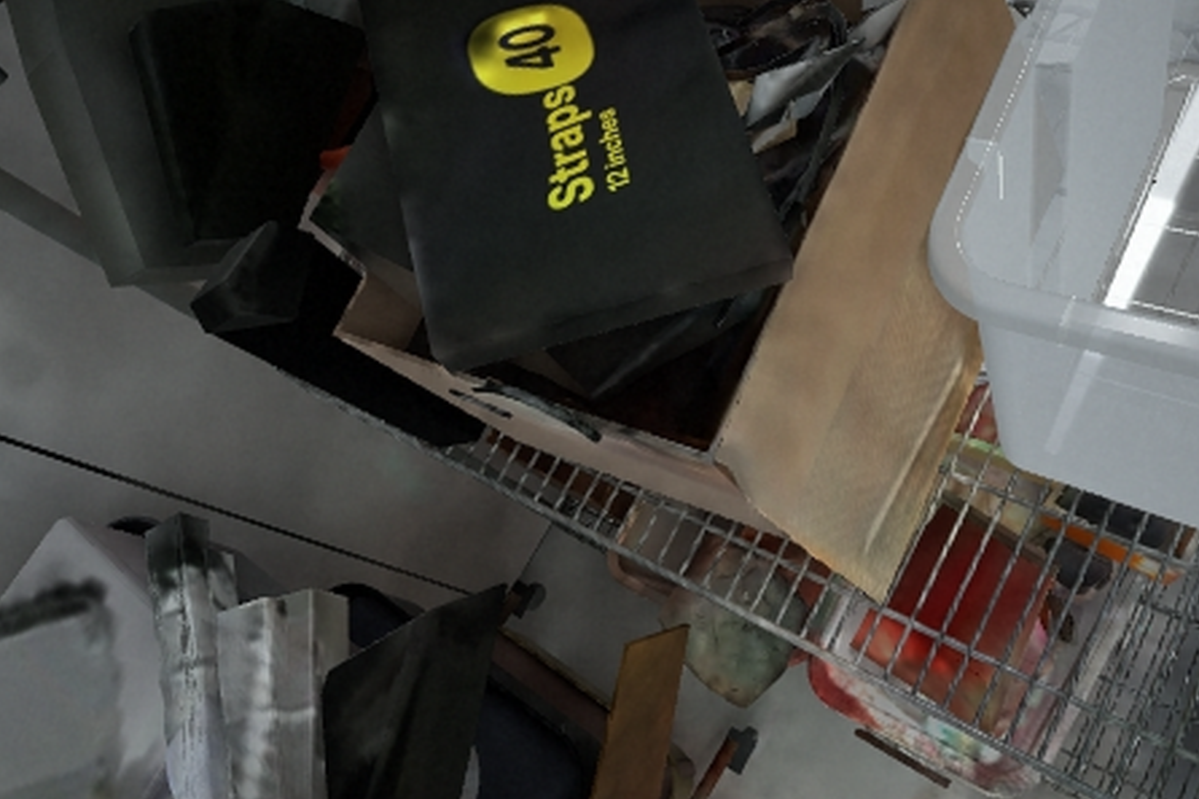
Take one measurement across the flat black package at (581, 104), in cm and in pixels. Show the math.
True size ≈ 16.6 cm
Edge pixels: (390, 157), (720, 66)
Apparent size = √((720 − 390)² + (157 − 66)²) = 342 px
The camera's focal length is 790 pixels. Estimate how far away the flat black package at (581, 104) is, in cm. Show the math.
Depth = focal length × true size ÷ apparent size = 790 × 16.6 ÷ 342 = 38.3 cm
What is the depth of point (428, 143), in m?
0.385
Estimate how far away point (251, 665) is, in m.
0.524
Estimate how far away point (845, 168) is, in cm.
39.4
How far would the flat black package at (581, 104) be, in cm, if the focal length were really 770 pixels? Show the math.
Depth = focal length × true size ÷ apparent size = 770 × 16.6 ÷ 342 = 37.4 cm
